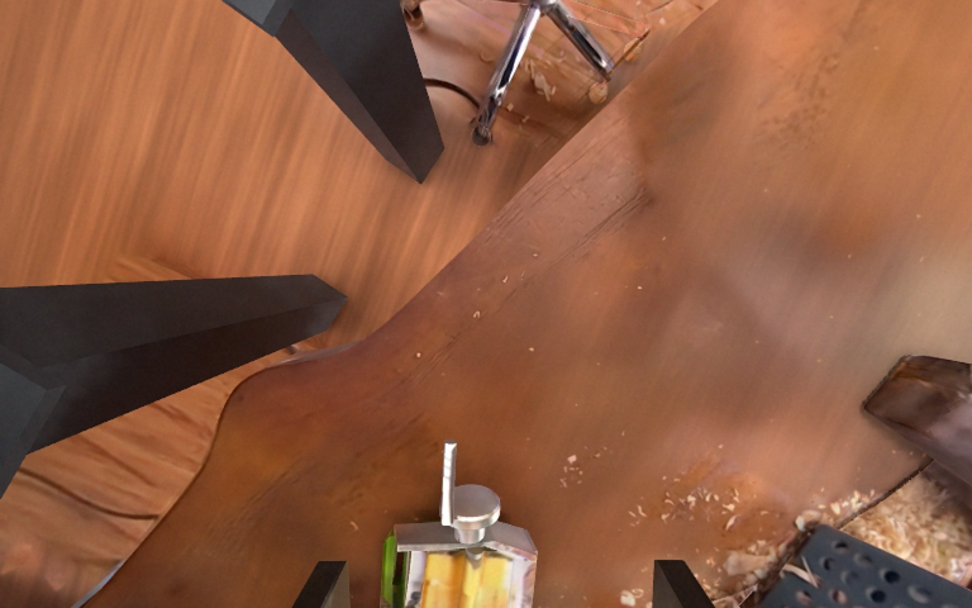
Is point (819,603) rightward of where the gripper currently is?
Yes

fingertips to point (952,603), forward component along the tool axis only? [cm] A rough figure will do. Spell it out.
Seven centimetres

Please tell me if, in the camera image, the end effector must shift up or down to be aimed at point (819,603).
Down

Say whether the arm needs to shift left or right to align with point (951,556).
Right

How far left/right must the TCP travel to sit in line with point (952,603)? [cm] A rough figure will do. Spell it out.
Right: twenty-five centimetres

